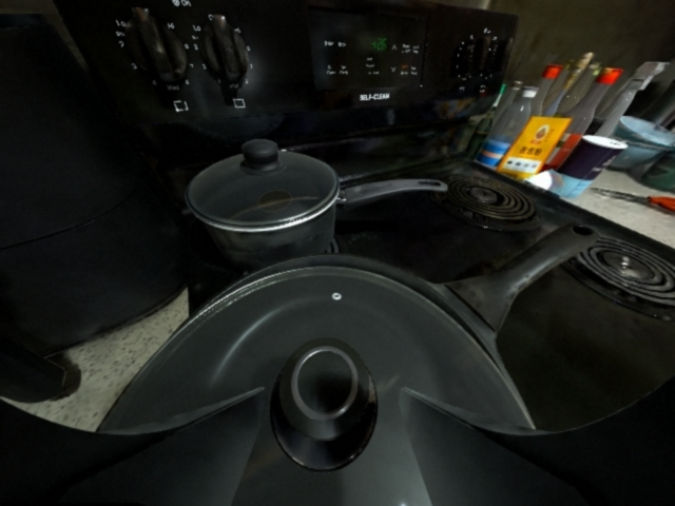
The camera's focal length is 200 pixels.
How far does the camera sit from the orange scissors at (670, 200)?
566mm
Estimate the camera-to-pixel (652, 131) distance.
733mm
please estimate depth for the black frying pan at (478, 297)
193mm
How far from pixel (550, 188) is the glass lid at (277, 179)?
641mm
